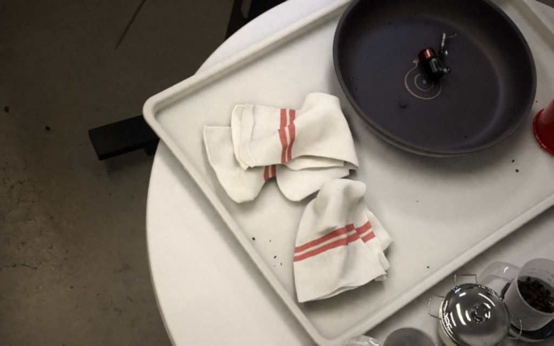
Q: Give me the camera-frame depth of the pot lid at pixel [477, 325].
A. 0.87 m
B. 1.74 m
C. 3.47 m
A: B. 1.74 m
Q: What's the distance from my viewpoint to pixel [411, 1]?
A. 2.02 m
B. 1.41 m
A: A. 2.02 m
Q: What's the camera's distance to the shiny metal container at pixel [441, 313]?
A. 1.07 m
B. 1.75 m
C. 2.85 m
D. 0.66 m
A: B. 1.75 m
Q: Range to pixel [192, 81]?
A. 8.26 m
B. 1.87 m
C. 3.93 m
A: B. 1.87 m
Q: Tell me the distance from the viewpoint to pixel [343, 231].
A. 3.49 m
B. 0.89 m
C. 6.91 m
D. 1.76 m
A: D. 1.76 m
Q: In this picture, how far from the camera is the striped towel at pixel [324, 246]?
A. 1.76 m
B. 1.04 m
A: A. 1.76 m
